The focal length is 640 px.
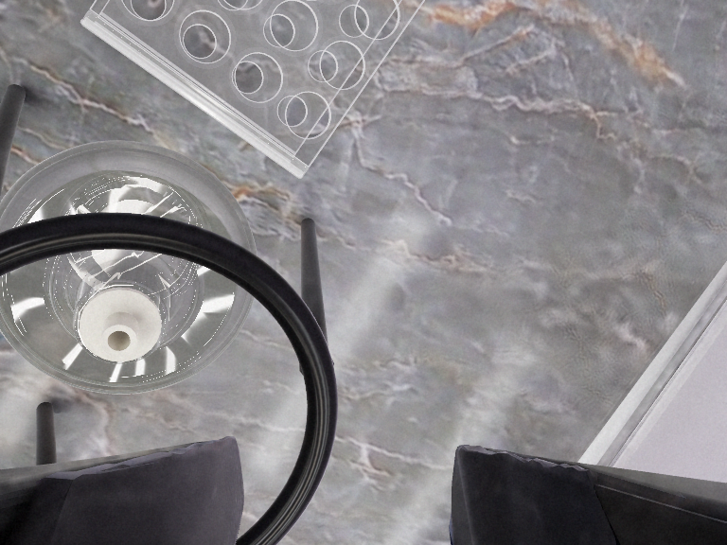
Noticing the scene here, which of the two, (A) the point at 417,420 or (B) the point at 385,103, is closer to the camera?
(B) the point at 385,103

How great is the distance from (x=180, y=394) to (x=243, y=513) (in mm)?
64

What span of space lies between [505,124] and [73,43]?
0.529ft

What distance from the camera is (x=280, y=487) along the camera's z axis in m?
0.28

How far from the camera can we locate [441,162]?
258 mm

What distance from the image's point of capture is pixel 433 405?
0.29 meters

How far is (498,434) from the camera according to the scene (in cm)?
30.5

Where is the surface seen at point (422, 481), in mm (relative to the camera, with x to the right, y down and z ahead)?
(28, 97, 300)

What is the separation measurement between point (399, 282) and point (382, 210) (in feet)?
0.10

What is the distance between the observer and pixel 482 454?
0.236 ft

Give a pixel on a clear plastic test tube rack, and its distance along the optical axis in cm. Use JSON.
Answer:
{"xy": [220, 97], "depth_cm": 19.4}

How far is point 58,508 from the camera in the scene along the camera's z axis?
0.123 feet

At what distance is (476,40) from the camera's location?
0.25 m

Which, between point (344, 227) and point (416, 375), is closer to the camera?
point (344, 227)

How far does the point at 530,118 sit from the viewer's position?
26.4 cm

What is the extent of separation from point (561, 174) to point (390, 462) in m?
0.15

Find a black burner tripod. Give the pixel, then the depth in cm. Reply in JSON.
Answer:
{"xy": [283, 305], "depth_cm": 11.8}

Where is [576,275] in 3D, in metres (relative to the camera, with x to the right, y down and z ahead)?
(0.097, 0.002, 0.293)

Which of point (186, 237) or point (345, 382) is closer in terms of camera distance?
point (186, 237)
